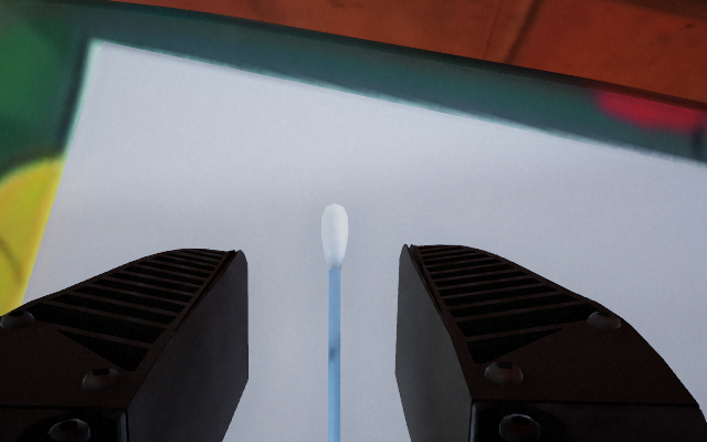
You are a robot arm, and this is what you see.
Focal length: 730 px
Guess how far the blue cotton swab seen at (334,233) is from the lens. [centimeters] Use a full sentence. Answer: In this image, the depth of the blue cotton swab seen at (334,233) is roughly 15.0 cm.
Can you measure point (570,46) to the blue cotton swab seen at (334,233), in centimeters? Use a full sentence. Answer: The estimated distance from the blue cotton swab seen at (334,233) to point (570,46) is 20.3 cm.
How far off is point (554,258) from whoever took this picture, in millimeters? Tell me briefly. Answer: Along the camera's viewing axis, point (554,258) is 155 mm out.
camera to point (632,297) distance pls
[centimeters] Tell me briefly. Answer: From the lens, point (632,297) is about 15.4 cm away.
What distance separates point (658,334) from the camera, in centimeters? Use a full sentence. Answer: From where the picture was taken, point (658,334) is about 15.2 cm away.
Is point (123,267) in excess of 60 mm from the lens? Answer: yes
